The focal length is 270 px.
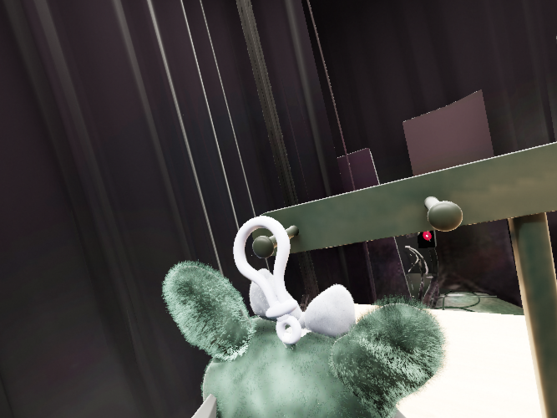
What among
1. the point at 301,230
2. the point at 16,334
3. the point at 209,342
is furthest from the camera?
the point at 16,334

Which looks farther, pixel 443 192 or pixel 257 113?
pixel 257 113

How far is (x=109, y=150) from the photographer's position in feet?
3.454

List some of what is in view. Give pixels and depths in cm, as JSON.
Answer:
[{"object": "dark green peg stand", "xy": [523, 204], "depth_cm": 10.5}]

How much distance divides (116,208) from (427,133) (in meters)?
1.678

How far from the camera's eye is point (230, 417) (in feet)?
0.290

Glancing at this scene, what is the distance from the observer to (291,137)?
153.8cm

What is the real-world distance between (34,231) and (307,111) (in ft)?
4.326

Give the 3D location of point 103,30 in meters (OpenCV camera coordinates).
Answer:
(-0.669, -0.684, 1.059)

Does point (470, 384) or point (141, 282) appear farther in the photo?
point (141, 282)

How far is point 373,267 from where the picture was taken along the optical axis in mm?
1458

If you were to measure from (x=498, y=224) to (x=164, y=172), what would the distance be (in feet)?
5.367

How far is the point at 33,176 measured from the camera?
0.945 meters

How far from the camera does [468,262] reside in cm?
159.8

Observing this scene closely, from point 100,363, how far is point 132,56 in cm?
120.1

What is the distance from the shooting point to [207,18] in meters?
1.471

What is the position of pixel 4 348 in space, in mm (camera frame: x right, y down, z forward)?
(-830, 422, 825)

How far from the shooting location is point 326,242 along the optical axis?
139mm
